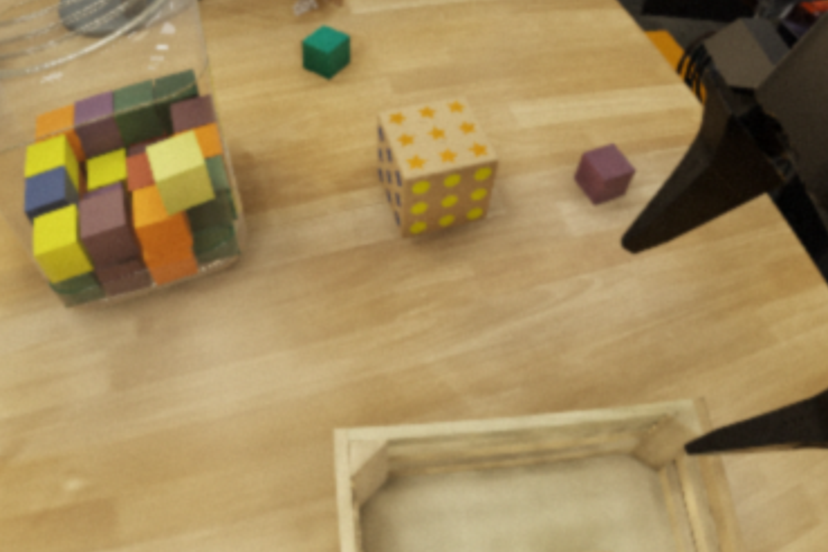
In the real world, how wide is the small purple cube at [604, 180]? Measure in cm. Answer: 3.5
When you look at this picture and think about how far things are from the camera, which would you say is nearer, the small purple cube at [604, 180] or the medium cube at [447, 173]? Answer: medium cube
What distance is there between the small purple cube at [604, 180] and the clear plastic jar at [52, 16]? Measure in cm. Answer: 30.6
